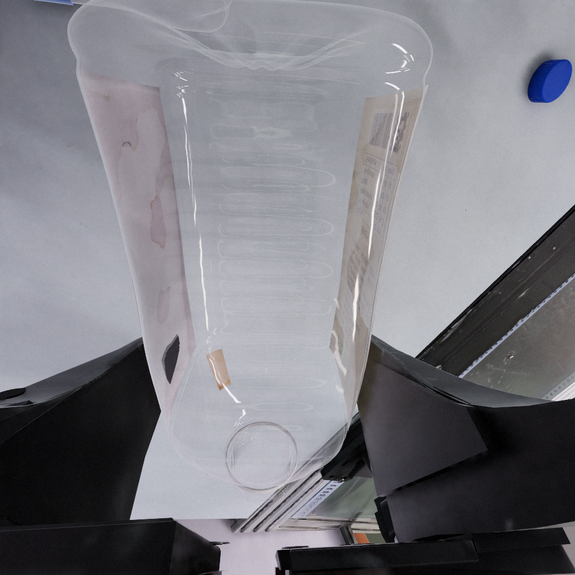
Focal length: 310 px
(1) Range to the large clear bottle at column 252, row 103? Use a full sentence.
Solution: From where the picture was taken, the large clear bottle at column 252, row 103 is about 61 millimetres away.
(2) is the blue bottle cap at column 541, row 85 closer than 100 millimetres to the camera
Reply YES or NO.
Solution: NO
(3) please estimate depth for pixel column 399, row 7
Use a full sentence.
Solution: The photo places pixel column 399, row 7 at a depth of 201 millimetres.
